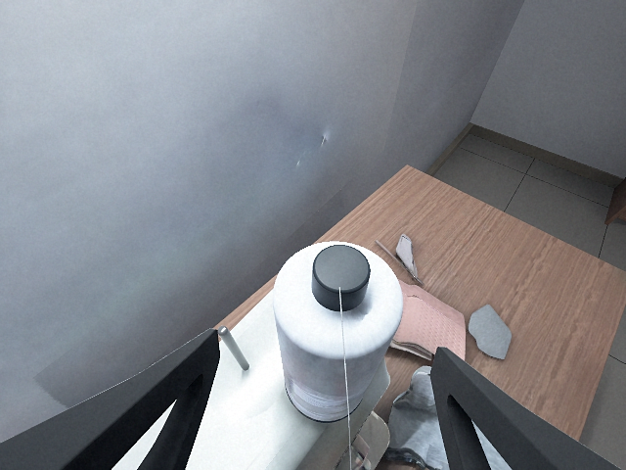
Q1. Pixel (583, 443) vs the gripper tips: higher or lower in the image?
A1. Pixel (583, 443) is lower in the image.

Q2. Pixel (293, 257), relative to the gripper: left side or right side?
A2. The answer is left.

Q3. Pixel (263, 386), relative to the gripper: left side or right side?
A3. The answer is left.

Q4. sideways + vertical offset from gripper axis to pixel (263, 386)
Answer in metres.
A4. The gripper should go 0.037 m left and 0.078 m down.

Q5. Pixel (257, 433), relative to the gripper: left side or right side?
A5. The answer is left.

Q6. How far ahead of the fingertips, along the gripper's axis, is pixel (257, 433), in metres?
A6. Pixel (257, 433): 0.025 m.

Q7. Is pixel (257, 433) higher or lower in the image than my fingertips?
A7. Pixel (257, 433) is lower in the image.

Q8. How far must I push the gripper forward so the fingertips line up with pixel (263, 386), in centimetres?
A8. 4.7 cm in the pointing direction.

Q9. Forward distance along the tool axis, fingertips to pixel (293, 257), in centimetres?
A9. 1.7 cm in the pointing direction.

